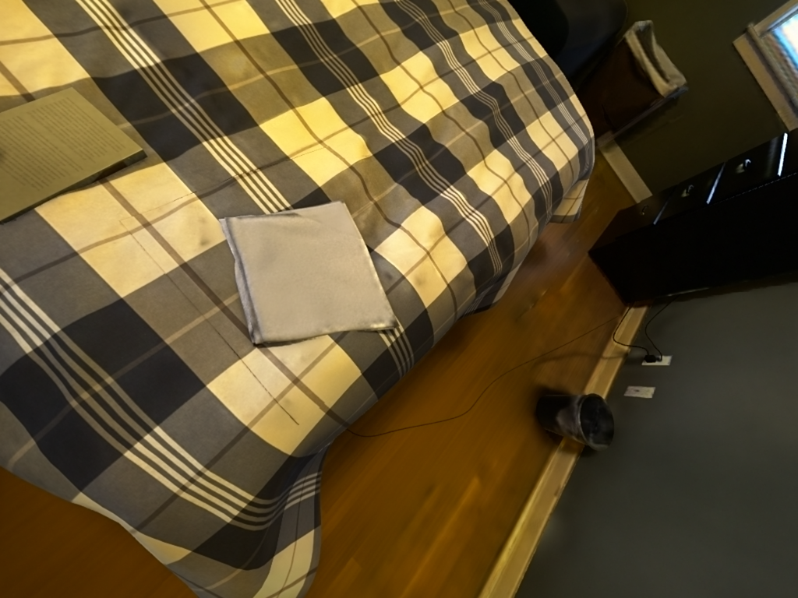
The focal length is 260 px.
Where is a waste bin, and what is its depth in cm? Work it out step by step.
Position in the image: (574, 415)
Edges: (568, 437), (585, 394)
Size in pixels = sqrt((585 - 568)**2 + (437 - 394)**2) = 46 px
Real size ~ 21.7 cm
Depth = focal length * real size / size in pixels = 260 * 21.7 / 46 = 122.7 cm
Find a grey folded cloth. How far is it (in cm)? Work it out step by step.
Position in the image: (326, 276)
Edges: (236, 284), (373, 263)
Size in pixels = sqrt((373 - 236)**2 + (284 - 263)**2) = 139 px
Real size ~ 20.3 cm
Depth = focal length * real size / size in pixels = 260 * 20.3 / 139 = 38.0 cm
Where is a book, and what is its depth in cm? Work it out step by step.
Position in the image: (71, 130)
Edges: (33, 100), (74, 189)
Size in pixels = sqrt((74 - 33)**2 + (189 - 100)**2) = 98 px
Real size ~ 11.9 cm
Depth = focal length * real size / size in pixels = 260 * 11.9 / 98 = 31.6 cm
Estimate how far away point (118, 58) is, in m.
0.408
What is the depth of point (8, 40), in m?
0.359
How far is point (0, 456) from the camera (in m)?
0.295
